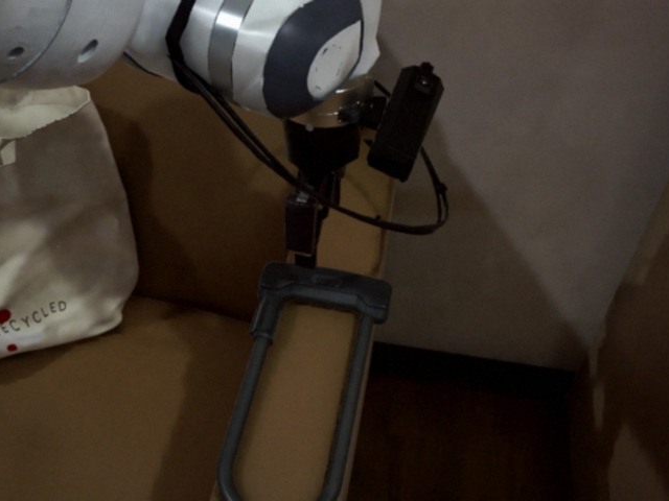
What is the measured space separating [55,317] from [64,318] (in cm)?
1.1

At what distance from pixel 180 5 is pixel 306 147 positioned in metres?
0.190

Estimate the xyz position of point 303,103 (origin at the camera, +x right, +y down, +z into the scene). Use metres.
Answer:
(-0.022, -0.103, 0.547)

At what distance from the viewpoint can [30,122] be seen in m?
0.974

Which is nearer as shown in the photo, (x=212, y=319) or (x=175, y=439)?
(x=175, y=439)

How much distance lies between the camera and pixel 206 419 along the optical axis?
3.280ft

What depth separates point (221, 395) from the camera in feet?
3.385

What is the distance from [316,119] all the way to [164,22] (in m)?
0.159

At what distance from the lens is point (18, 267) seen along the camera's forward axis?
3.141 feet

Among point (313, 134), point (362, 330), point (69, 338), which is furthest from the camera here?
point (69, 338)

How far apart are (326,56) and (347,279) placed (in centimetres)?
32.7

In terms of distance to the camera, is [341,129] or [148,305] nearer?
[341,129]

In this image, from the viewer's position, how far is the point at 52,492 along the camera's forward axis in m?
0.902

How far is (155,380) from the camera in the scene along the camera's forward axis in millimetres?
1030

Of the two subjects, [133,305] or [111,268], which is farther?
[133,305]

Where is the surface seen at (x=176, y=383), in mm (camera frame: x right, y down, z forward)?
(-210, 177, 1031)

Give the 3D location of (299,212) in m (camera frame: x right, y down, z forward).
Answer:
(-0.031, -0.034, 0.694)

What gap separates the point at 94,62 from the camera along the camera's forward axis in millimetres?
348

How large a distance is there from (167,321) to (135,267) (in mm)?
92

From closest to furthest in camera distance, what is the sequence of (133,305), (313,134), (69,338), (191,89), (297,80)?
(297,80) < (191,89) < (313,134) < (69,338) < (133,305)

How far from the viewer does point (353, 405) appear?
0.731 meters

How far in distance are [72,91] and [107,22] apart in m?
0.659

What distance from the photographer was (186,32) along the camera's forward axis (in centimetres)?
53.4
